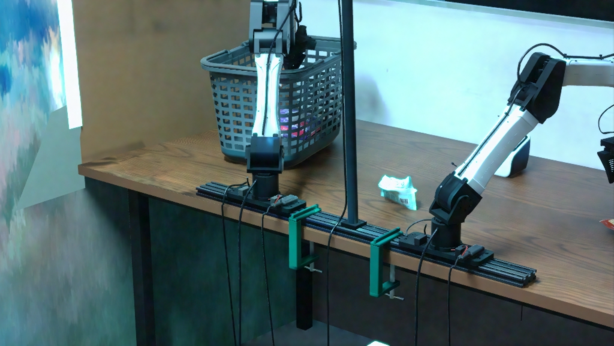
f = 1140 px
Measured from the camera, point (160, 110) is three hundred twenty centimetres away.
Between point (439, 340) and point (87, 84), the one that lies farther from the camera is point (439, 340).
The estimated depth of the grey plastic basket at (306, 149) from the camera is three hundred two centimetres.
Weighing point (136, 115) against point (337, 227) for camera distance, the nearer is point (337, 227).
Along the camera's viewing axis, point (412, 164) is three hundred two centimetres out.
From the viewpoint of this photo, point (307, 245) is three hundred sixty-seven centimetres away.
